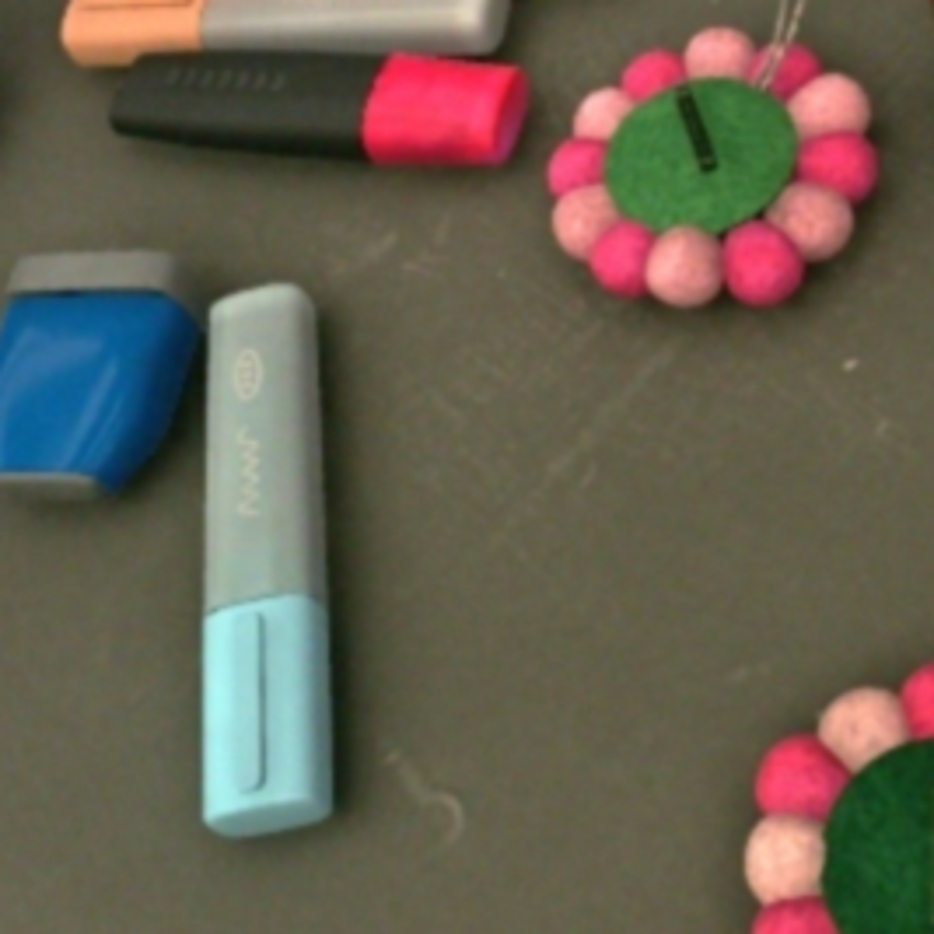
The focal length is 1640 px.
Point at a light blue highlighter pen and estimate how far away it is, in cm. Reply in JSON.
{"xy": [278, 467], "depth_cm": 33.7}
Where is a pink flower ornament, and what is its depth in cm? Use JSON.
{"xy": [795, 120], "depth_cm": 35.3}
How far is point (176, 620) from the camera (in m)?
0.34
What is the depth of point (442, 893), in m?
0.30
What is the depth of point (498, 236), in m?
0.38
